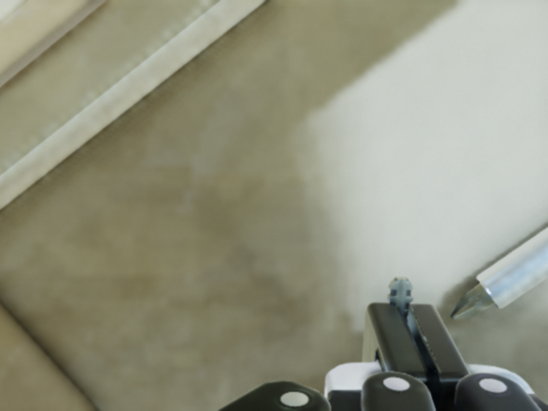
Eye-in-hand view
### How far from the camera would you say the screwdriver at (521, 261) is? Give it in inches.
6.7 inches

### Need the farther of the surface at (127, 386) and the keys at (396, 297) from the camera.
the surface at (127, 386)

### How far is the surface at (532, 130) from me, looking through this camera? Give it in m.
0.182 metres

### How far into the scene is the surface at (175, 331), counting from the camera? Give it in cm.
19.4 centimetres

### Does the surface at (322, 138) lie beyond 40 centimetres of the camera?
no

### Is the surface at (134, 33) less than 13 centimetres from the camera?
yes

